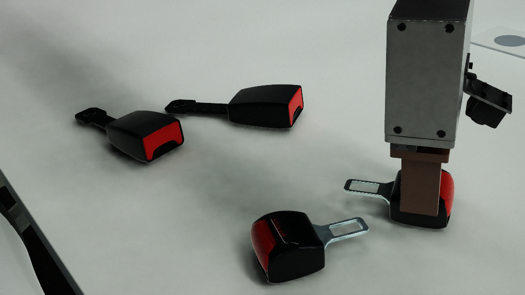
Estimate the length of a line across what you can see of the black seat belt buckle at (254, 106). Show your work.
Actual size ≈ 16.0 cm
Edge pixels: (166, 106), (303, 106)
Size in pixels = 303 − 166 = 137 px
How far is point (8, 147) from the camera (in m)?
0.652
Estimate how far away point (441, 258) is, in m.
0.439
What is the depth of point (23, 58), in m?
0.894
